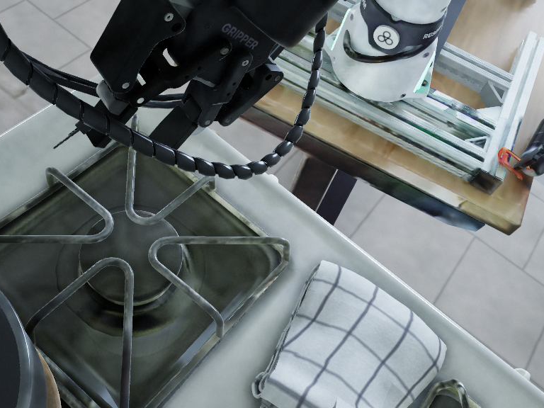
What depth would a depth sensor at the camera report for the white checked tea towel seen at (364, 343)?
18.0 inches.
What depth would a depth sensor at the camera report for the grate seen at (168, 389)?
17.6 inches.
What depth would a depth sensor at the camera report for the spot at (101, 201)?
21.5 inches.
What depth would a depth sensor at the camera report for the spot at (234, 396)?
18.2 inches.
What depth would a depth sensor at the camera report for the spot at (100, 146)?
13.4 inches.
